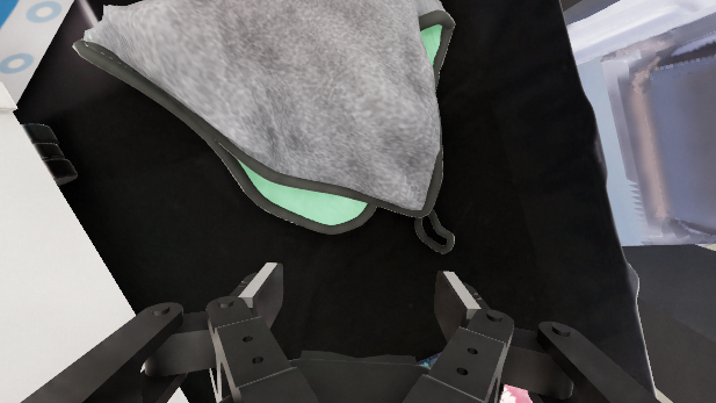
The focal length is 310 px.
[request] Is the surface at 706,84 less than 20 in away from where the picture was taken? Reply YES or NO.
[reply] YES
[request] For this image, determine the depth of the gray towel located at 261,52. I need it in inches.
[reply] About 7.8 in
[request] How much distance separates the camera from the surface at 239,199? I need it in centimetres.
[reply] About 23.6 cm
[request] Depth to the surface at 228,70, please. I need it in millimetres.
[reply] About 186 mm
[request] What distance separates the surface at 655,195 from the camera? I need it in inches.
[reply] About 14.9 in
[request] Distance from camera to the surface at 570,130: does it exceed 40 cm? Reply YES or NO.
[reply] NO
